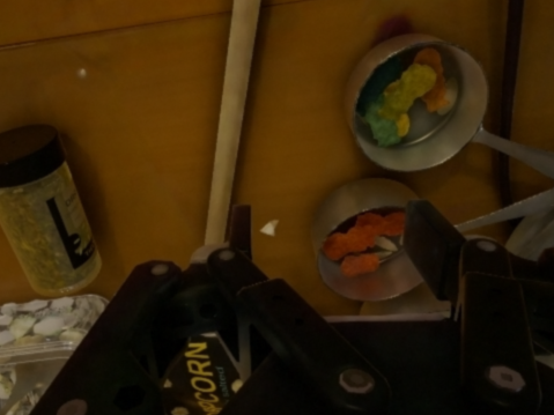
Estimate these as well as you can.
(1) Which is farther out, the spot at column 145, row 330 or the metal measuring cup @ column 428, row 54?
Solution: the metal measuring cup @ column 428, row 54
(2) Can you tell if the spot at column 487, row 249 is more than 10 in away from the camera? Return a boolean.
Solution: false
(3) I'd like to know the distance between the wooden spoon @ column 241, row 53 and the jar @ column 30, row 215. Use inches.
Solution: 5.1 in
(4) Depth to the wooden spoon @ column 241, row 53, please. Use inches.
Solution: 8.0 in
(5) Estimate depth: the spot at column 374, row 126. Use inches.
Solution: 9.0 in
